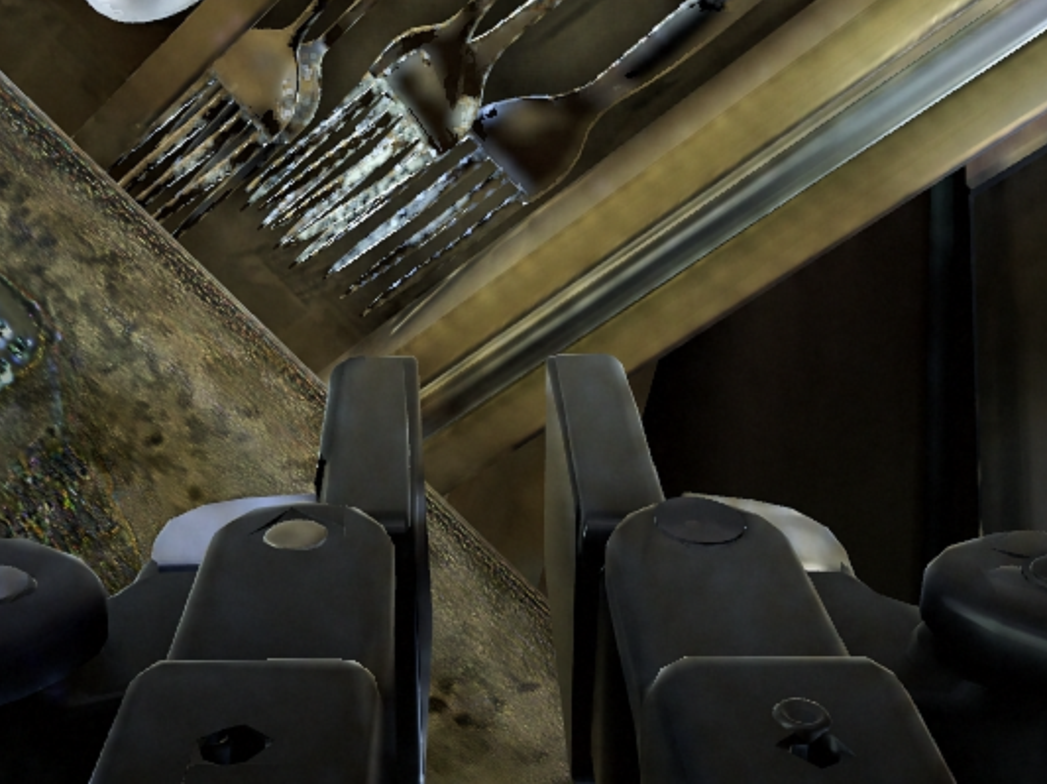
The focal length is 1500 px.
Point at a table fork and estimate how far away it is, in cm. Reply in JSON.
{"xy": [537, 158], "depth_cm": 36.0}
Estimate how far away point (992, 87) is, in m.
0.30
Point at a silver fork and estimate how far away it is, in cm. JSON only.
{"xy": [444, 44], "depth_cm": 34.2}
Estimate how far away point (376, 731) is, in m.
0.07
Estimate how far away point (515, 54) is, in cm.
35.2
